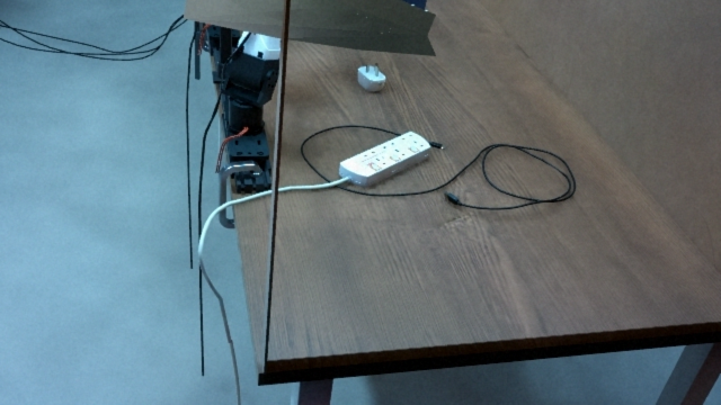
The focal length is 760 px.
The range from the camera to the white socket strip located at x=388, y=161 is 1.42 meters.
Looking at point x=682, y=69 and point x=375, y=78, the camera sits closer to point x=682, y=69.
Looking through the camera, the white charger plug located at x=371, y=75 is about 1.69 meters away.
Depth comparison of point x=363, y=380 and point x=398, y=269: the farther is point x=363, y=380.
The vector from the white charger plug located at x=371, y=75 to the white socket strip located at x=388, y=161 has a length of 0.33 meters.
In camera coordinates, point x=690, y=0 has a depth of 1.37 meters.
